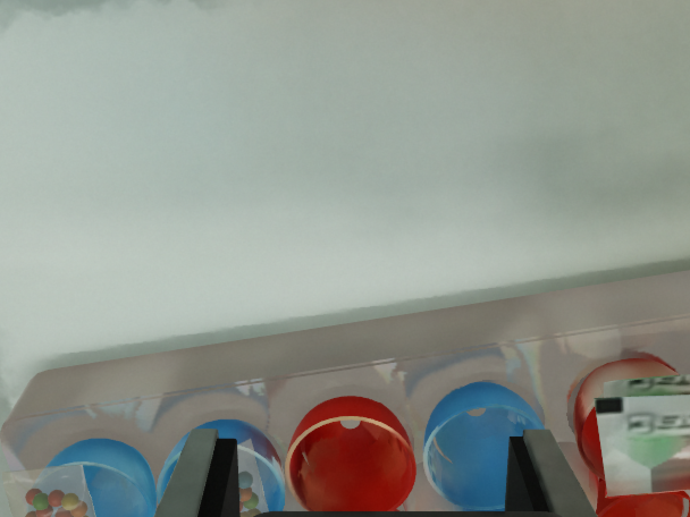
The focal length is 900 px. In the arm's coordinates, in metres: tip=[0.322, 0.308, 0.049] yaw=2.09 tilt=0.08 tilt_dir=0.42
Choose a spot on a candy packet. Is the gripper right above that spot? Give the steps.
Candy packet: pixel (33, 496)
Spot straight below the gripper: (362, 259)
Offset right in the image ~ -0.075 m
Offset up in the image ~ -0.040 m
Image right, in the arm's axes = (cos(yaw), sin(yaw)) = (cos(2.09), sin(2.09)) = (-0.496, 0.868)
Image up, in the arm's axes = (-sin(yaw), cos(yaw)) = (-0.868, -0.496)
Move = offset right * image right + offset up * image up = -0.075 * (-0.496, 0.868) + (-0.040) * (-0.868, -0.496) = (0.072, -0.045) m
New position = tip + move = (0.322, 0.308) + (0.072, -0.045) = (0.394, 0.263) m
Length of the move = sqrt(0.072**2 + (-0.045)**2) = 0.085 m
Lined up (within 0.02 m)? 0.085 >= 0.02, so no
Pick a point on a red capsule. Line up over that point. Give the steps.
Red capsule: pixel (368, 456)
Spot straight below the gripper: (362, 259)
Offset right in the image ~ 0.001 m
Offset up in the image ~ -0.046 m
Image right, in the arm's axes = (cos(yaw), sin(yaw)) = (cos(2.09), sin(2.09)) = (-0.496, 0.868)
Image up, in the arm's axes = (-sin(yaw), cos(yaw)) = (-0.868, -0.496)
Move = offset right * image right + offset up * image up = 0.001 * (-0.496, 0.868) + (-0.046) * (-0.868, -0.496) = (0.039, 0.024) m
New position = tip + move = (0.322, 0.308) + (0.039, 0.024) = (0.361, 0.332) m
Length of the move = sqrt(0.039**2 + 0.024**2) = 0.046 m
Lined up before the move (within 0.02 m)? 0.046 >= 0.02, so no
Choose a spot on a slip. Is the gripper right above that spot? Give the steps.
Slip: pixel (654, 443)
Spot straight below the gripper: (362, 259)
Offset right in the image ~ 0.061 m
Offset up in the image ~ -0.024 m
Image right, in the arm's axes = (cos(yaw), sin(yaw)) = (cos(2.09), sin(2.09)) = (-0.496, 0.868)
Image up, in the arm's axes = (-sin(yaw), cos(yaw)) = (-0.868, -0.496)
Move = offset right * image right + offset up * image up = 0.061 * (-0.496, 0.868) + (-0.024) * (-0.868, -0.496) = (-0.009, 0.065) m
New position = tip + move = (0.322, 0.308) + (-0.009, 0.065) = (0.313, 0.373) m
Length of the move = sqrt((-0.009)**2 + 0.065**2) = 0.066 m
Lined up (within 0.02 m)? 0.066 >= 0.02, so no
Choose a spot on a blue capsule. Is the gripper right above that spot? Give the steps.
Blue capsule: pixel (473, 479)
Spot straight below the gripper: (362, 259)
Offset right in the image ~ 0.027 m
Offset up in the image ~ -0.046 m
Image right, in the arm's axes = (cos(yaw), sin(yaw)) = (cos(2.09), sin(2.09)) = (-0.496, 0.868)
Image up, in the arm's axes = (-sin(yaw), cos(yaw)) = (-0.868, -0.496)
Move = offset right * image right + offset up * image up = 0.027 * (-0.496, 0.868) + (-0.046) * (-0.868, -0.496) = (0.027, 0.046) m
New position = tip + move = (0.322, 0.308) + (0.027, 0.046) = (0.349, 0.354) m
Length of the move = sqrt(0.027**2 + 0.046**2) = 0.053 m
Lined up (within 0.02 m)? 0.053 >= 0.02, so no
